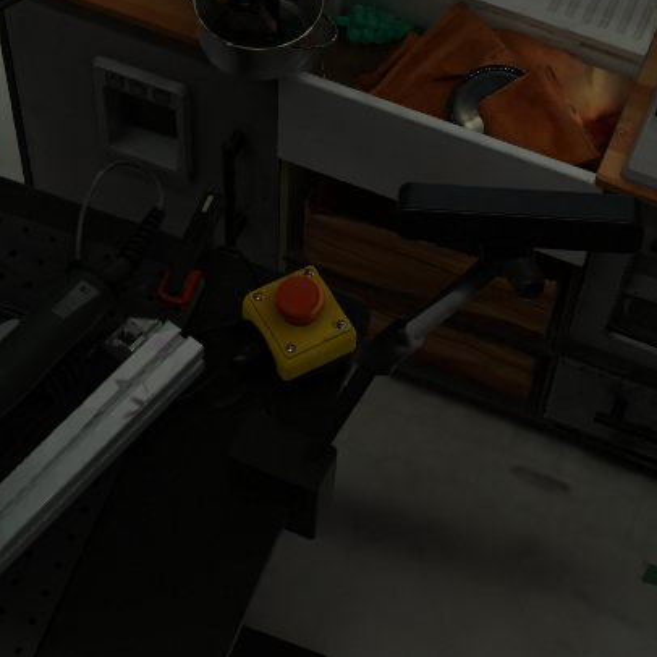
From where the picture was taken, the stop button near (300, 347) is about 161cm away.
The range from the camera to the spot at pixel (36, 29) is 213cm.
In the real scene, the stop button near (300, 347) and the spot at pixel (36, 29) are separated by 69cm, point to point.
Between the spot at pixel (295, 364) and the spot at pixel (332, 144), the one that lies farther from the camera is the spot at pixel (332, 144).
When the spot at pixel (314, 110) and the spot at pixel (47, 368) are compared by camera distance, the farther is the spot at pixel (314, 110).
